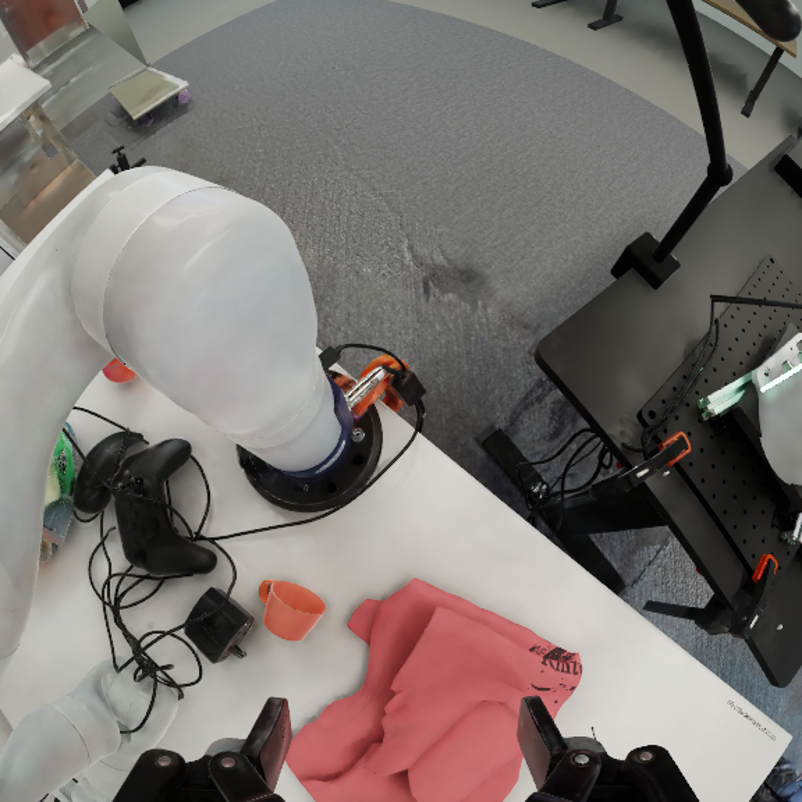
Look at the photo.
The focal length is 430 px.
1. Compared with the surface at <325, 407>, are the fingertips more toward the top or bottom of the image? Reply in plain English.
The fingertips are closer to the bottom edge than the surface at <325, 407>.
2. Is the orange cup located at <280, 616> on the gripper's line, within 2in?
nope
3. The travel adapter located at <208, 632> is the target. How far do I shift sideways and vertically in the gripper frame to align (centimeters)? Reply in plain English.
In the tool frame, pointing the fingers straight at the travel adapter located at <208, 632> calls for a shift of 18.7cm to the left and 8.8cm down.
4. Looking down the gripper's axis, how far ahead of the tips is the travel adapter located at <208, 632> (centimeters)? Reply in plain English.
The gripper's remaining advance to be level with the travel adapter located at <208, 632> is 21.7cm.
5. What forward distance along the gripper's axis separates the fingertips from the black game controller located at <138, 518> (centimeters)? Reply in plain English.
Only counting the approach direction, the black game controller located at <138, 518> is forward of the fingertip plane by 25.3cm.
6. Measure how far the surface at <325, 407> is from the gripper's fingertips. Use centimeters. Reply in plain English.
From the fingertips, the distance to the surface at <325, 407> comes to 22.1cm.
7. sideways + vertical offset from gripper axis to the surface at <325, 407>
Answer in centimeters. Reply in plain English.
To line the gripper up with the surface at <325, 407> in its own frame, it should move 5.7cm to the left and 12.9cm up.
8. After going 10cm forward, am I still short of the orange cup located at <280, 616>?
yep
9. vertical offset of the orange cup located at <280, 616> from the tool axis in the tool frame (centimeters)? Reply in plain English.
The TCP, moving up or down in the gripper's frame to center on the orange cup located at <280, 616>, needs to go 6.1cm down.
